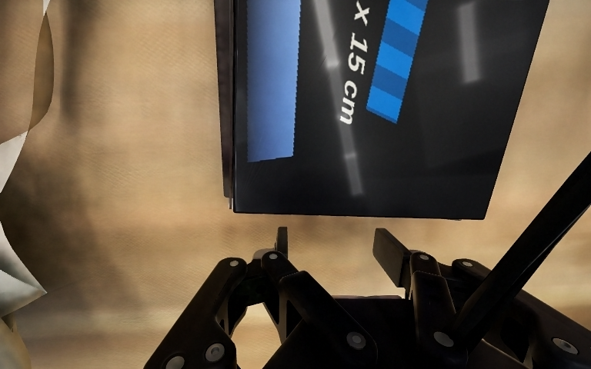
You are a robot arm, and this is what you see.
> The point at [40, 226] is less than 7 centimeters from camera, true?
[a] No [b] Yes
a
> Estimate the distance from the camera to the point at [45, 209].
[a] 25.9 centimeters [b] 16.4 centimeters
b
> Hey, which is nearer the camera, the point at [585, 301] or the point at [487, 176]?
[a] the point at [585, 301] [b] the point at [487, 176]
b
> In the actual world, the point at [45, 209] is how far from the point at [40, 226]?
1.6 centimeters.
